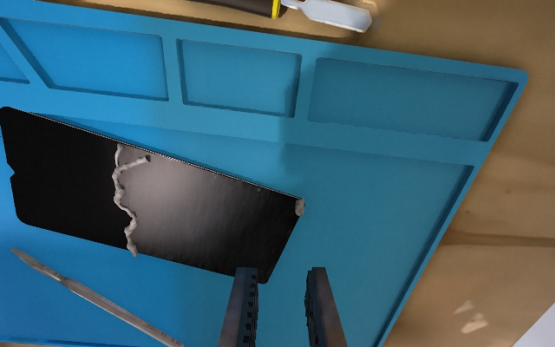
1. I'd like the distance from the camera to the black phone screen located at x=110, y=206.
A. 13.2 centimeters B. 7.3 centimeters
A
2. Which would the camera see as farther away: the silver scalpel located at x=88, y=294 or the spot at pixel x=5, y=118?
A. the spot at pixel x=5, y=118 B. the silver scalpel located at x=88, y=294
B
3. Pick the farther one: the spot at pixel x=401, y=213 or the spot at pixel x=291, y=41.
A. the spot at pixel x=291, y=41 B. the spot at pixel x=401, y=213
B
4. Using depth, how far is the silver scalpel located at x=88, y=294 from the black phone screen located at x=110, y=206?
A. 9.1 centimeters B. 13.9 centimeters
A
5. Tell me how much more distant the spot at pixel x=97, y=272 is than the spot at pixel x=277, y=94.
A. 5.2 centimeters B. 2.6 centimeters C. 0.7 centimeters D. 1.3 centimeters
A
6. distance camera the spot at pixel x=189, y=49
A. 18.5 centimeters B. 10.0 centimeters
B
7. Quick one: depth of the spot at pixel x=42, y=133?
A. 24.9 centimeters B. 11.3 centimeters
B
